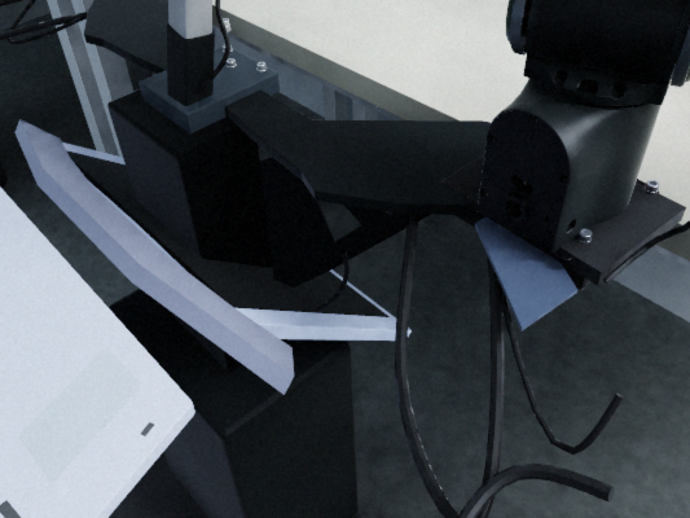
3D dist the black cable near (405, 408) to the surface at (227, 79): 329 mm
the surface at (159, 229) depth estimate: 623 mm
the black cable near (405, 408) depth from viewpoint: 394 mm
